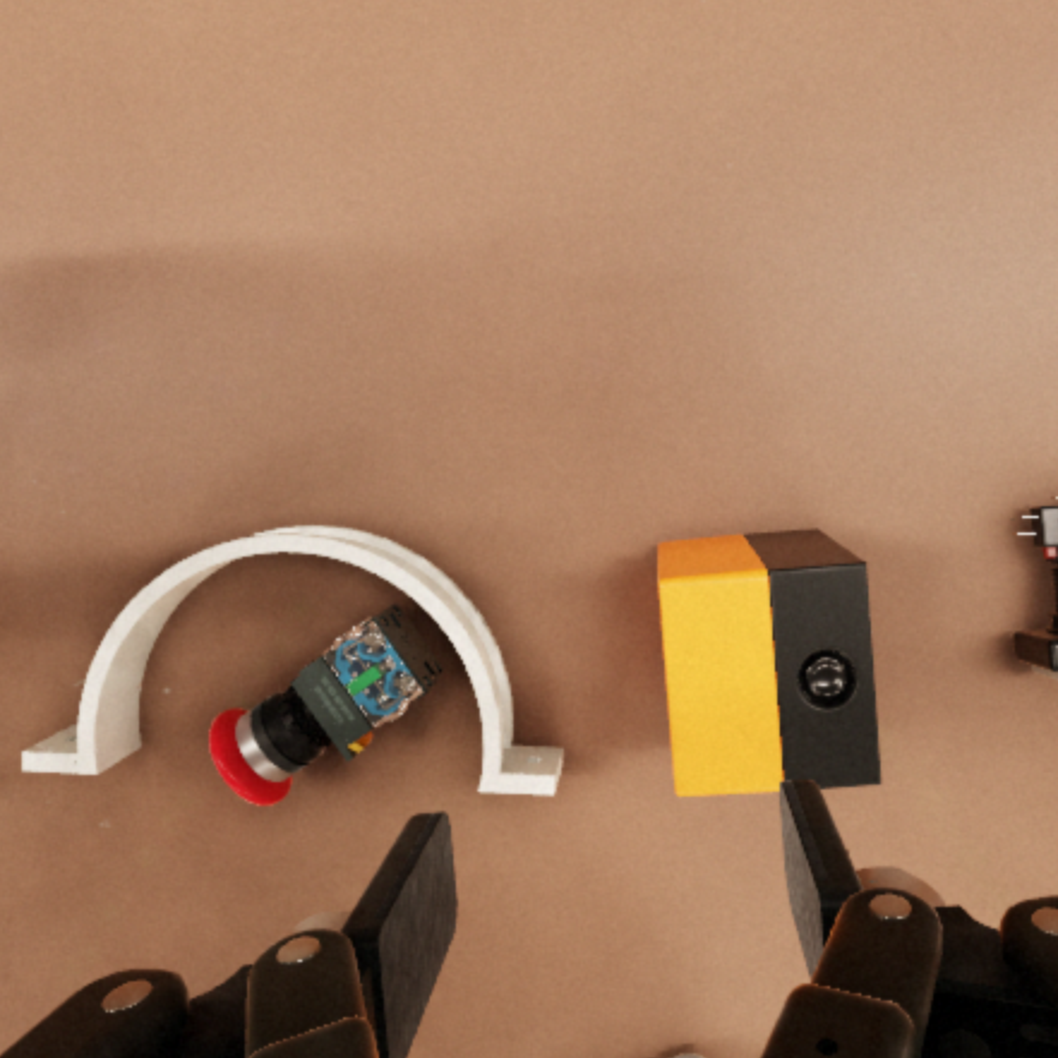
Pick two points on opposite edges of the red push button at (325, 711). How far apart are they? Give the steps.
True size ≈ 3.7 cm
Edges: (300, 671), (355, 757)
Apparent size = √((355 - 300)² + (757 - 671)²) = 102 px
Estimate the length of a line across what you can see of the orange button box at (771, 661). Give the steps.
True size ≈ 6.3 cm
Edges: (665, 669), (872, 655)
Apparent size = √((872 - 665)² + (669 - 655)²) = 207 px
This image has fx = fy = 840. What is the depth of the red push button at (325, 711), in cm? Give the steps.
Depth = focal length × true size / apparent size = 840 × 3.7 / 102 = 30.5 cm
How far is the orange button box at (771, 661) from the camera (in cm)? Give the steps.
Depth = focal length × true size / apparent size = 840 × 6.3 / 207 = 25.6 cm
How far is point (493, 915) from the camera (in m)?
0.34
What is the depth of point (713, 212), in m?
0.33
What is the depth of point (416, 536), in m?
0.33
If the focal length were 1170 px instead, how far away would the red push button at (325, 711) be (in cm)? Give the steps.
Depth = focal length × true size / apparent size = 1170 × 3.7 / 102 = 42.4 cm
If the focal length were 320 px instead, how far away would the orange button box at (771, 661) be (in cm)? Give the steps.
Depth = focal length × true size / apparent size = 320 × 6.3 / 207 = 9.7 cm
